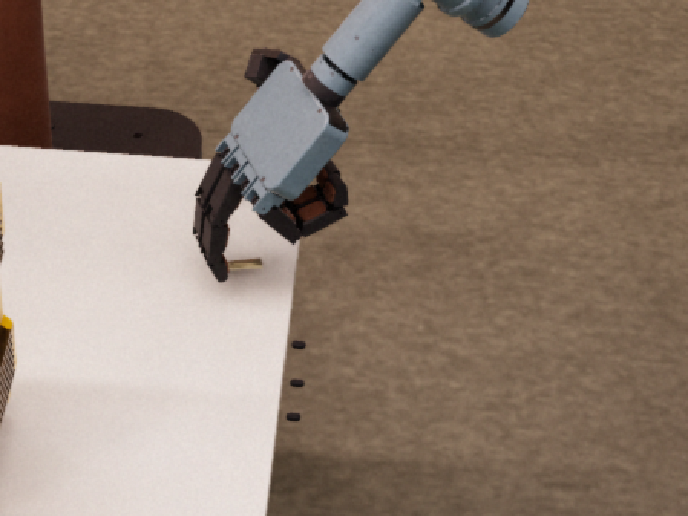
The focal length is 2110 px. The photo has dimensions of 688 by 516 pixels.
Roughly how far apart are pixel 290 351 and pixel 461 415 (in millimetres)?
253

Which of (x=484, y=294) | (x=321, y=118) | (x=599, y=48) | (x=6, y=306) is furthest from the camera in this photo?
(x=599, y=48)

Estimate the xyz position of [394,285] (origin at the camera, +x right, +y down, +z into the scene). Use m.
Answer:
(0.071, 0.039, 2.952)

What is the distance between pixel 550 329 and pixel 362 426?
1.056 feet

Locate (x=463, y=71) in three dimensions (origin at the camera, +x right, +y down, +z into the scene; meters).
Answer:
(0.189, -0.295, 3.328)

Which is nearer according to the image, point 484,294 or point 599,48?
point 484,294

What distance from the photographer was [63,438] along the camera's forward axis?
1.880 metres

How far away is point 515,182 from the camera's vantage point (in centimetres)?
312.7

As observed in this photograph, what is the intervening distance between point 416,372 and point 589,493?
29.9cm

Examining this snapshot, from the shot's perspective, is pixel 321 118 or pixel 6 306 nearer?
pixel 321 118

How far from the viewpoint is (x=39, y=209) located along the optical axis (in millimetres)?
2109

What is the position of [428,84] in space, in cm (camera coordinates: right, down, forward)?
(13.2, -27.1, 329.8)

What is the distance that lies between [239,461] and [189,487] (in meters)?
0.053

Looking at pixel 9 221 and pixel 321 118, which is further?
pixel 9 221

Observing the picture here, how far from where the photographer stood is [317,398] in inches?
109.58

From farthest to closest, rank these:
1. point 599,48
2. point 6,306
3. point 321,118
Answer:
point 599,48, point 6,306, point 321,118

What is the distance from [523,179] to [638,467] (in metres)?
0.582

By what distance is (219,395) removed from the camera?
1.926 meters

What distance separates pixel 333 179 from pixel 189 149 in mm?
810

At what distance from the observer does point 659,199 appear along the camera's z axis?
311.1 centimetres

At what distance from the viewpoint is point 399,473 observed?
269.0cm

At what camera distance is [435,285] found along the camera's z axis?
2955mm

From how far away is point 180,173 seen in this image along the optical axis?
2157 millimetres
